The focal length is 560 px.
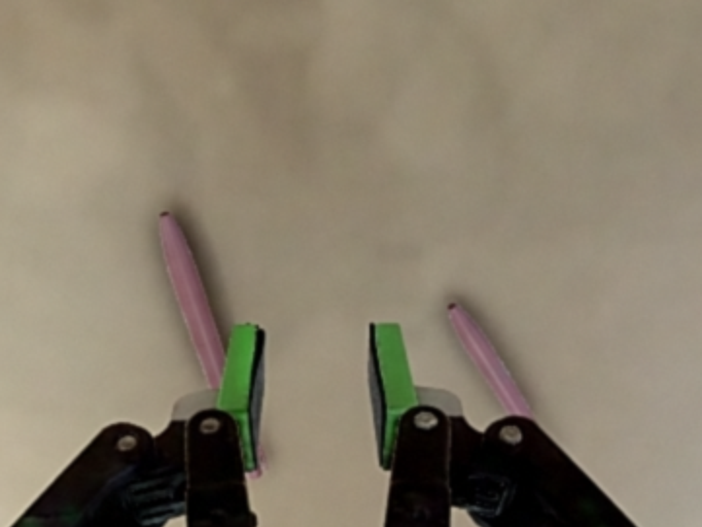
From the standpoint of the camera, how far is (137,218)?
18.6cm

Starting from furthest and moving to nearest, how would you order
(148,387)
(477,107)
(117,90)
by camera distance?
(148,387) → (477,107) → (117,90)

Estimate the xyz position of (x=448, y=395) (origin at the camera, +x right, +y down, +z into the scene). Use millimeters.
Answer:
(25, 33, 137)

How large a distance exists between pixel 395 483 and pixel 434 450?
15 millimetres

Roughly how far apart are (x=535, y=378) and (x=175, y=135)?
193mm

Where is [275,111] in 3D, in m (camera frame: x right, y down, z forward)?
(-0.024, -0.049, 0.174)

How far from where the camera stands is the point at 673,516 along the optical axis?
37.7 centimetres

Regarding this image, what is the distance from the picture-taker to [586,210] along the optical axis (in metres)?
0.211

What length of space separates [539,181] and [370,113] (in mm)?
70

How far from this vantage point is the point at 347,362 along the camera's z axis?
0.769 feet

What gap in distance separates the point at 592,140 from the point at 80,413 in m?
0.246

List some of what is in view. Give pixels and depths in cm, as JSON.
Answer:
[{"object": "dusky pink pen", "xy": [179, 263], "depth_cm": 18.7}]

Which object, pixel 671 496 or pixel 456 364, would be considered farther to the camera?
pixel 671 496

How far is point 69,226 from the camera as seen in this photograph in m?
0.183

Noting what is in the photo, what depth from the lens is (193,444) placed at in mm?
112

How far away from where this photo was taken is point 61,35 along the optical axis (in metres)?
0.149

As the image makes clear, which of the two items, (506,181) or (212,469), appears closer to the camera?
(212,469)

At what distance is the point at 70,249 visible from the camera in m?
0.188
